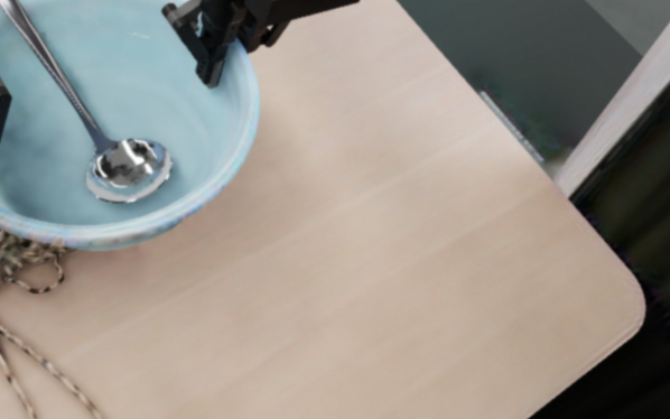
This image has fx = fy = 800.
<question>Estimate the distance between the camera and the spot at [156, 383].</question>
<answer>28.3 inches.</answer>
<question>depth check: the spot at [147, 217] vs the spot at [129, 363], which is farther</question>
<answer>The spot at [129, 363], it's more distant.</answer>
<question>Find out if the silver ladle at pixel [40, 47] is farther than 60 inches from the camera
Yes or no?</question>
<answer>no</answer>
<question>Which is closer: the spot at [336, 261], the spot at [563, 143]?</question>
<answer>The spot at [336, 261], it seems.</answer>
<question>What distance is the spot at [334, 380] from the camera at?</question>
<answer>That's 29.3 inches.</answer>
